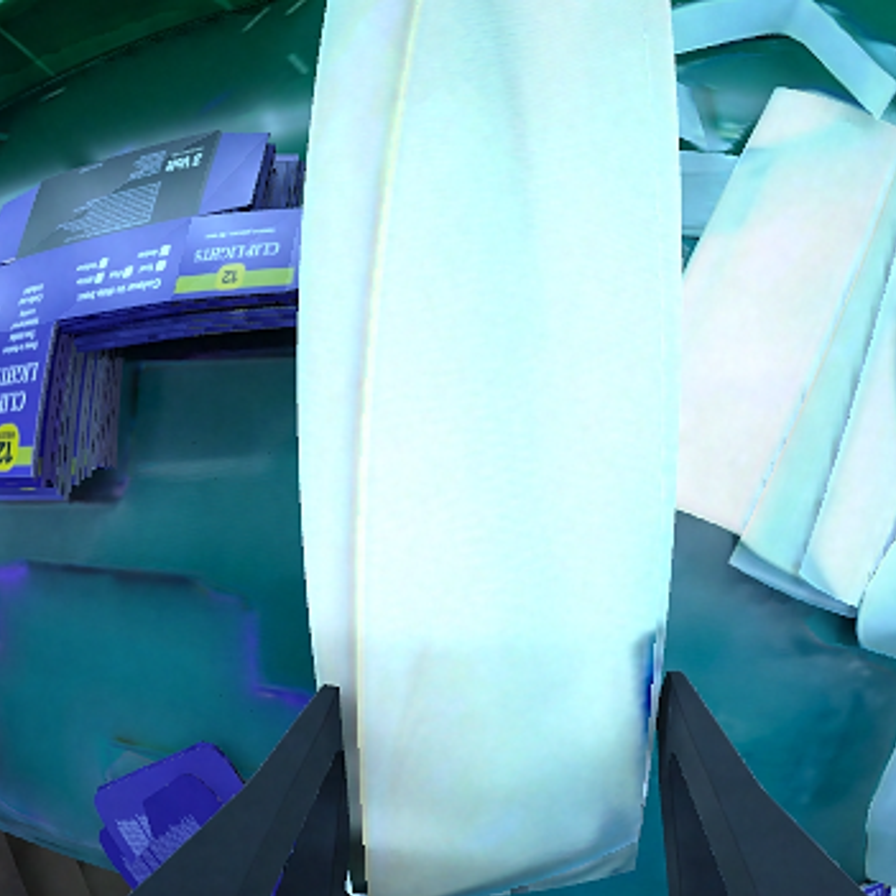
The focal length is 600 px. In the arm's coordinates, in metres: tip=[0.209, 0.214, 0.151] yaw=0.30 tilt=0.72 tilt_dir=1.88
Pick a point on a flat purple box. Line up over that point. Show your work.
Flat purple box: pixel (47, 231)
Spot straight below the gripper: (516, 607)
Error right in the image ≈ -0.199 m
Error up in the image ≈ 0.152 m
Image right, in the arm's axes = (cos(yaw), sin(yaw)) = (cos(0.30), sin(0.30)) = (0.955, 0.296)
Image up, in the arm's axes = (-sin(yaw), cos(yaw)) = (-0.296, 0.955)
Move = error right · image right + error up · image up = -0.199 · (0.955, 0.296) + 0.152 · (-0.296, 0.955) = (-0.235, 0.086) m
Target = tip + move = (0.209, 0.214) + (-0.235, 0.086) = (-0.026, 0.300) m
Distance to move = √((-0.235)² + 0.086²) = 0.250 m
Lined up before the move (within 0.02 m)? 0.250 ≥ 0.02, so no
